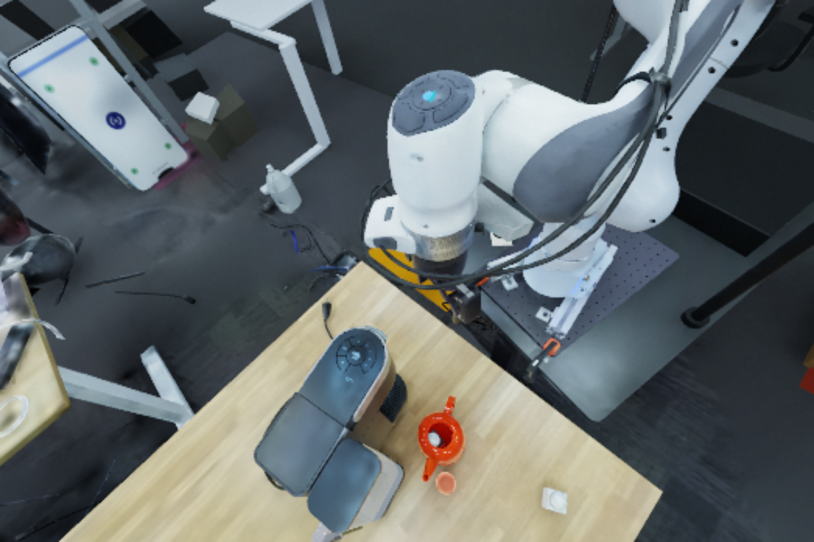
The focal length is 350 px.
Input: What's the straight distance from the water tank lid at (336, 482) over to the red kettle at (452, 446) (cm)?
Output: 29.4 cm
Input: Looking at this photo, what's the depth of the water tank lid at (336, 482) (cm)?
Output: 54.3 cm
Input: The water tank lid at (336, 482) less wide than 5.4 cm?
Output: no
